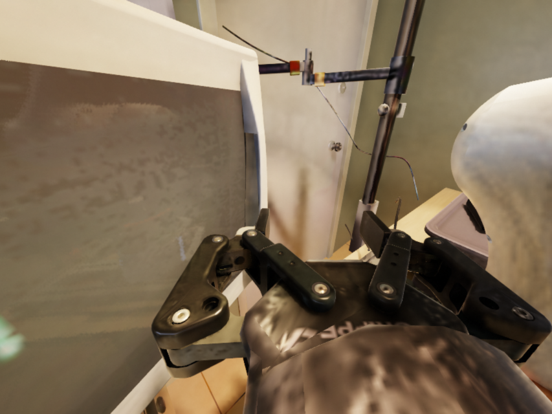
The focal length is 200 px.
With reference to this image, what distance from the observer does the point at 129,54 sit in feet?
0.37

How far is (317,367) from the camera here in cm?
3.8

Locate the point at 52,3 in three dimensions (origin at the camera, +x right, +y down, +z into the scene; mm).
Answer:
(-89, -82, 89)

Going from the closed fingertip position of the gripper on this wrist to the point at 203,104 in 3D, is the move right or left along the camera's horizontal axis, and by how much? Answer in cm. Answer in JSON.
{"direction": "left", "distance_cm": 9.0}

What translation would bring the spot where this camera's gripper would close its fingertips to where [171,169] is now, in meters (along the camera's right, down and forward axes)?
(-0.107, -0.033, -0.027)

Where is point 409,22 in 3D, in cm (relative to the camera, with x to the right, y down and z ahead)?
(27.4, -37.2, 37.0)

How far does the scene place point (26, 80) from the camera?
8.7cm

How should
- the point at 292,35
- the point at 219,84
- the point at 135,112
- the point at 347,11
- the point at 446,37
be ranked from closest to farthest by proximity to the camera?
1. the point at 135,112
2. the point at 219,84
3. the point at 292,35
4. the point at 347,11
5. the point at 446,37

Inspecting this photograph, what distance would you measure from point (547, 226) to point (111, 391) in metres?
0.32

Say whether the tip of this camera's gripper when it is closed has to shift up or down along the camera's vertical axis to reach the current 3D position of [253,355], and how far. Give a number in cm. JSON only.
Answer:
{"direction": "down", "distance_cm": 3.9}

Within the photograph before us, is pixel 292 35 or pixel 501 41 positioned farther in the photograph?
pixel 501 41

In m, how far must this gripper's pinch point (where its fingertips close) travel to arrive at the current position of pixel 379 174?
0.45

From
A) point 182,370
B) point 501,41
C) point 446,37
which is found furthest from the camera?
point 446,37

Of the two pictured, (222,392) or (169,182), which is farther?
(222,392)

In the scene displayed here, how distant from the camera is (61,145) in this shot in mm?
98

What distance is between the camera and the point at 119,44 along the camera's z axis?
0.11 m

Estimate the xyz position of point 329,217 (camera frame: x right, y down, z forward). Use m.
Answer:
(0.438, 0.085, 1.478)

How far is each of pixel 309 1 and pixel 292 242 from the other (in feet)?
3.75

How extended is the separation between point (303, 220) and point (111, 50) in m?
1.20

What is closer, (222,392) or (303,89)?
(303,89)

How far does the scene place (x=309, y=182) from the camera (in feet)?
3.77

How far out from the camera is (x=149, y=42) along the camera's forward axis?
12.0 cm

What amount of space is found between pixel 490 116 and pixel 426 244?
0.406 ft

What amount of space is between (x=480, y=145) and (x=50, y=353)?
303mm

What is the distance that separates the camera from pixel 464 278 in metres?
0.09

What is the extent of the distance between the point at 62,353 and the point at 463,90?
70.81 inches

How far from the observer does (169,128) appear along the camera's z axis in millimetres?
138
